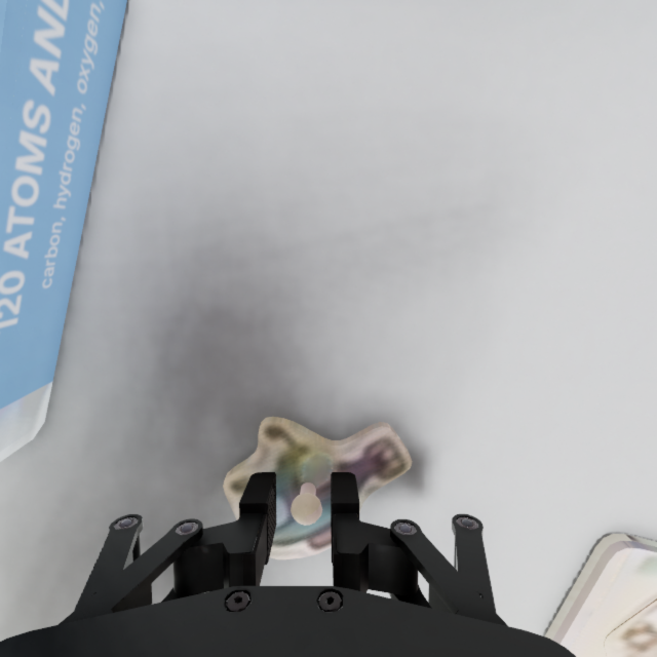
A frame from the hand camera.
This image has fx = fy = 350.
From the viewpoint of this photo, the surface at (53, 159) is 8 centimetres away.
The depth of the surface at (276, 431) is 11 centimetres.
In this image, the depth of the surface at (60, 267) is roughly 10 centimetres.
